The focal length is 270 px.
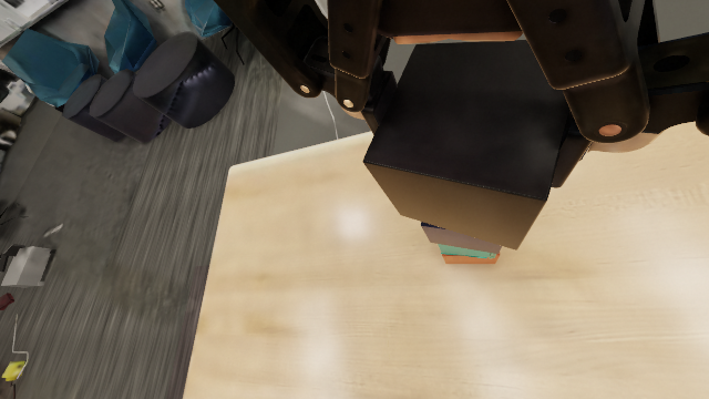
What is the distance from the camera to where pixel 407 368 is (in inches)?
10.73

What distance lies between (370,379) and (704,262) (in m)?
0.314

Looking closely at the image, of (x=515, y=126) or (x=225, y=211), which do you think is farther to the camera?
(x=225, y=211)

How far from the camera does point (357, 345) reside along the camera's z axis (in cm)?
29.8

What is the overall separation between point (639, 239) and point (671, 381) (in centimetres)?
11.1

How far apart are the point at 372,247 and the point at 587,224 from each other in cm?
22.2

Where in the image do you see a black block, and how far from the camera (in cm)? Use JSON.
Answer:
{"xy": [475, 104], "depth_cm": 10.1}

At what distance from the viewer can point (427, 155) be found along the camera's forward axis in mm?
101

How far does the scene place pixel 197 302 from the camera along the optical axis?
167.2cm

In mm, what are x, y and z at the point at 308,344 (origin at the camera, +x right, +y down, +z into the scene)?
(-55, 174, 319)

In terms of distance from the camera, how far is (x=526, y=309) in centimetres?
25.4

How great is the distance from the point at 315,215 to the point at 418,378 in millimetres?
230

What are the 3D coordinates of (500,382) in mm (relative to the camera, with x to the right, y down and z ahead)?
(133, 167, 242)

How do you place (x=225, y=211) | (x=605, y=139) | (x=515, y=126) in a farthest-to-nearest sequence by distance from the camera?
(x=225, y=211), (x=515, y=126), (x=605, y=139)

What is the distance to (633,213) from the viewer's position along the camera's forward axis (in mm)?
251

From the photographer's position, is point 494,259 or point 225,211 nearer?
point 494,259

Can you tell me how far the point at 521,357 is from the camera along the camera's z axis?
243 mm

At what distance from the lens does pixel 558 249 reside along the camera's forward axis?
26.2cm
